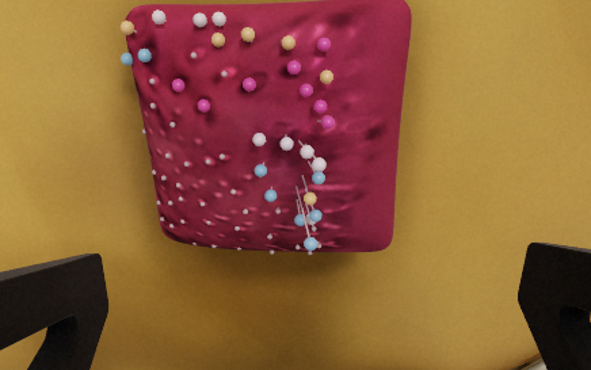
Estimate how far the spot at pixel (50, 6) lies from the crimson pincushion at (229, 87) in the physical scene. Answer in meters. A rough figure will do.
0.07 meters
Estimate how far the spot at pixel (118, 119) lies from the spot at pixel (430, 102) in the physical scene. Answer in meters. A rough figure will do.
0.11 meters
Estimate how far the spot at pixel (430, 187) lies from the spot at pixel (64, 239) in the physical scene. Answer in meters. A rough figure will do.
0.15 meters
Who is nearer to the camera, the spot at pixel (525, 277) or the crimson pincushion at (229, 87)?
The spot at pixel (525, 277)
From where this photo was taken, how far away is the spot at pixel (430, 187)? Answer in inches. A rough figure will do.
7 inches
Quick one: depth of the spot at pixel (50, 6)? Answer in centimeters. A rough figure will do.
15 centimeters
